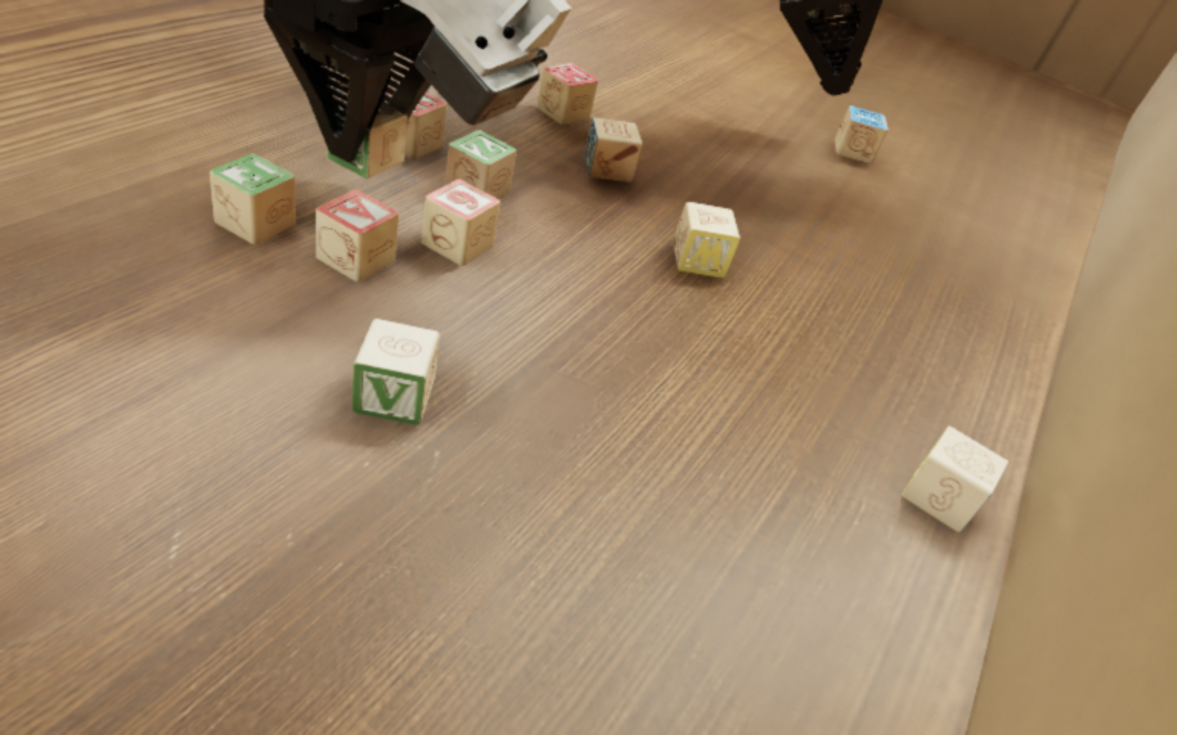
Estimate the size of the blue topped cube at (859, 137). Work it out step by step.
Real span ≈ 4.1 cm
Edge pixels: (850, 158), (871, 111)
Span in the image = √((871 - 850)² + (158 - 111)²) = 51 px
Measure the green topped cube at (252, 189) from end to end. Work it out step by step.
Real span ≈ 4.8 cm
Edge pixels: (249, 154), (257, 243)
Span in the image = √((257 - 249)² + (243 - 154)²) = 89 px
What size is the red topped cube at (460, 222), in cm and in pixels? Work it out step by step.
Real span ≈ 4.4 cm
Edge pixels: (424, 203), (493, 239)
Span in the image = √((493 - 424)² + (239 - 203)²) = 78 px
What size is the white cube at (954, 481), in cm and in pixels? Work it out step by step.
Real span ≈ 4.0 cm
Edge pixels: (932, 516), (979, 444)
Span in the image = √((979 - 932)² + (516 - 444)²) = 86 px
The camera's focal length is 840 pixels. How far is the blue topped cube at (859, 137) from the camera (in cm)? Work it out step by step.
Distance from the camera = focal length × real span / span in the image = 840 × 4.1 / 51 = 67.5 cm
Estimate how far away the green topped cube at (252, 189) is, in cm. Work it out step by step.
Distance from the camera = focal length × real span / span in the image = 840 × 4.8 / 89 = 45.3 cm
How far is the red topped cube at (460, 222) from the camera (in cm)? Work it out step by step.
Distance from the camera = focal length × real span / span in the image = 840 × 4.4 / 78 = 47.4 cm
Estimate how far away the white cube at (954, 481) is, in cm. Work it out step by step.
Distance from the camera = focal length × real span / span in the image = 840 × 4.0 / 86 = 39.1 cm
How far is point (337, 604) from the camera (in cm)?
29.6
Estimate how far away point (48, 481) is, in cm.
30.8
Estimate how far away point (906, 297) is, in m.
0.532
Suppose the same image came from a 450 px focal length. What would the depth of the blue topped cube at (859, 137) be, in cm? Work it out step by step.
Distance from the camera = focal length × real span / span in the image = 450 × 4.1 / 51 = 36.2 cm
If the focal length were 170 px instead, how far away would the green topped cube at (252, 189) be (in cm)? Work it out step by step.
Distance from the camera = focal length × real span / span in the image = 170 × 4.8 / 89 = 9.2 cm
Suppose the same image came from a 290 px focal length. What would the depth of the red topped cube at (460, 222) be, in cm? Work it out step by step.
Distance from the camera = focal length × real span / span in the image = 290 × 4.4 / 78 = 16.4 cm
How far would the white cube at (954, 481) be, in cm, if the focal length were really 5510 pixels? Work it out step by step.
Distance from the camera = focal length × real span / span in the image = 5510 × 4.0 / 86 = 256.3 cm
